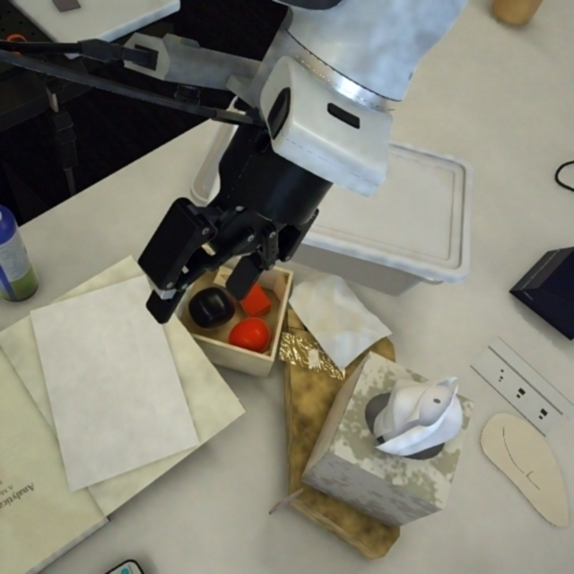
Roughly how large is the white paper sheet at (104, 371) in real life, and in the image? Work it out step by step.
True size ~ 21.1 cm
Edge pixels: (80, 295), (135, 468)
Size in pixels = sqrt((135 - 80)**2 + (468 - 295)**2) = 182 px
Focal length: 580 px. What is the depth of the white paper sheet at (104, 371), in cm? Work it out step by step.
Distance from the camera = focal length * true size / size in pixels = 580 * 21.1 / 182 = 67.2 cm
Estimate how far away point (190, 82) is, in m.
0.371
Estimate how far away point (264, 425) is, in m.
0.704
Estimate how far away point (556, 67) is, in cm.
117.1
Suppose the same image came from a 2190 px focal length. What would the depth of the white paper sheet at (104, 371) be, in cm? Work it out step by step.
Distance from the camera = focal length * true size / size in pixels = 2190 * 21.1 / 182 = 253.9 cm
